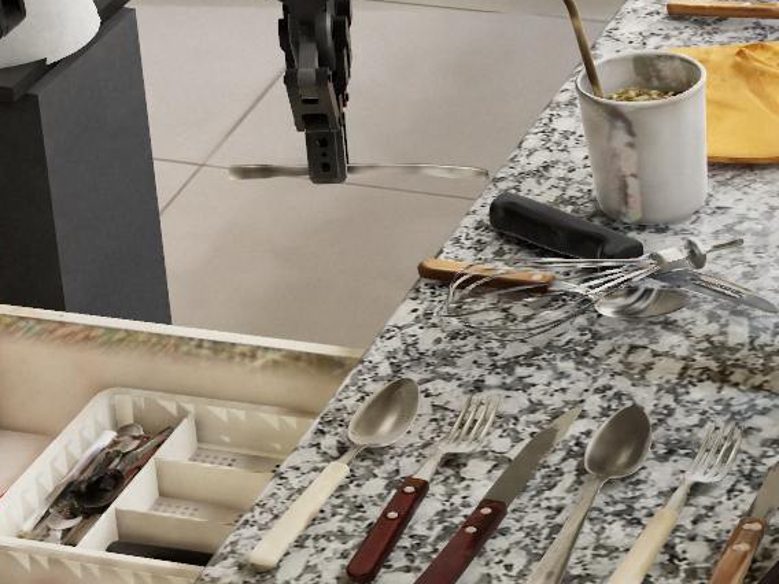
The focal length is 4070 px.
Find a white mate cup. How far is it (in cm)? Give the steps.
Position in the image: (652, 139)
Edges: (640, 49), (642, 224)
Size in pixels = √((642 - 640)² + (224 - 49)²) = 175 px
Physical size ≈ 11.0 cm
Distance from the camera = focal length × physical size / size in pixels = 4070 × 11.0 / 175 = 255.8 cm
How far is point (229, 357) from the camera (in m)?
2.550
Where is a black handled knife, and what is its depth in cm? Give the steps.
Position in the image: (594, 244)
Edges: (561, 253), (575, 215)
Size in pixels = √((575 - 561)² + (253 - 215)²) = 40 px
Physical size ≈ 2.5 cm
Distance from the camera = focal length × physical size / size in pixels = 4070 × 2.5 / 40 = 254.4 cm
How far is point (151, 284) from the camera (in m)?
2.902
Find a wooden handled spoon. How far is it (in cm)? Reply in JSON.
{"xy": [660, 299], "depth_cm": 236.9}
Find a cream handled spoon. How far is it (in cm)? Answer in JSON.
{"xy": [372, 422], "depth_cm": 228.3}
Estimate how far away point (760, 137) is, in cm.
253.1
